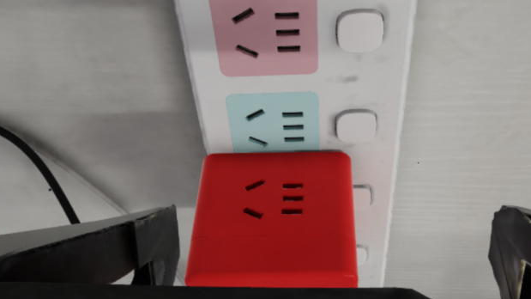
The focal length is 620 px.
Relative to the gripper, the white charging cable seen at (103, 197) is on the left.
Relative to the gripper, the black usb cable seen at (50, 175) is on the left.
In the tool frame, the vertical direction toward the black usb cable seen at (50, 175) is down.
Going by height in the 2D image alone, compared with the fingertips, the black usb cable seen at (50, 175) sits higher.
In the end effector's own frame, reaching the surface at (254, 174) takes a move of 28 mm to the left, 21 mm down and 86 mm forward.
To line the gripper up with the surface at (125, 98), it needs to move 85 mm to the left.
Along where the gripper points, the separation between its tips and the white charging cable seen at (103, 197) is 138 mm.
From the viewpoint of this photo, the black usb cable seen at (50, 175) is 260 mm away.
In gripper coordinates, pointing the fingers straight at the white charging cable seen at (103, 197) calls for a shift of 108 mm to the left and 55 mm down.
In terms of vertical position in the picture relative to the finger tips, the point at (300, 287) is further down.
